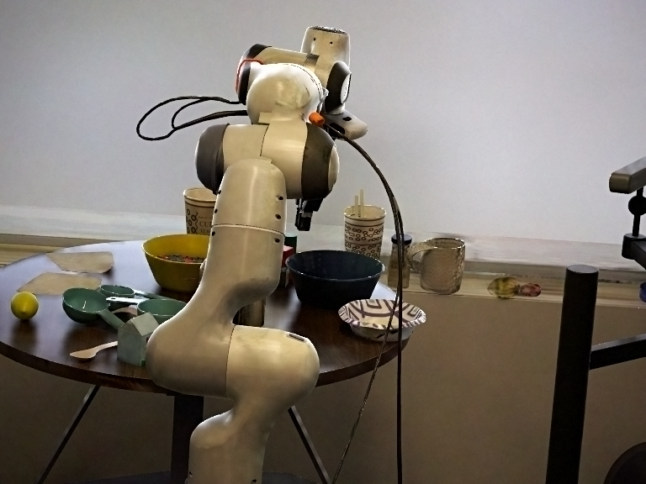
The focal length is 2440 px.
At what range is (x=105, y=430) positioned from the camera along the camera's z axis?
5.106 meters

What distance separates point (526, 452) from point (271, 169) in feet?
5.491

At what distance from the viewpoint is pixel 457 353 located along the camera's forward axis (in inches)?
198.04

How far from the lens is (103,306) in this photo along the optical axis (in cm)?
414.8

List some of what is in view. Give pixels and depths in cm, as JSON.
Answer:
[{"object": "medium measuring cup", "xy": [85, 302], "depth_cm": 416.2}, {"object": "dark blue bowl", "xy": [338, 278], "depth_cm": 438.3}, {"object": "mug", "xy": [447, 279], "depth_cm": 497.5}, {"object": "yellow bowl", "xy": [170, 268], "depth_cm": 427.7}]

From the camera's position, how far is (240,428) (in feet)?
11.654

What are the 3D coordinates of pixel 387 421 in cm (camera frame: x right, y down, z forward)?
(13.4, 37.4, 508.0)

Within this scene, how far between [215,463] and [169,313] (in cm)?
57.7

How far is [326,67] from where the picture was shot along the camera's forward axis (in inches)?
158.56

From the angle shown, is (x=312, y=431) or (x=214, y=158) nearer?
(x=214, y=158)

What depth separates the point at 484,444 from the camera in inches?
200.31

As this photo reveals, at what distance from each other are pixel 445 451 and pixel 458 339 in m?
0.249

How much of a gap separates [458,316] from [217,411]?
54.4 cm

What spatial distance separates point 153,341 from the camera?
355.9 centimetres

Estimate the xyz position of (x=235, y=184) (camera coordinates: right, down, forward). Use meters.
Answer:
(-0.129, -0.085, 3.577)

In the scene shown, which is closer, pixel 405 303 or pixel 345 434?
pixel 405 303

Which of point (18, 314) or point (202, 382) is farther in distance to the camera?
point (18, 314)

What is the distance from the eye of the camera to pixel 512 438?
5082 millimetres
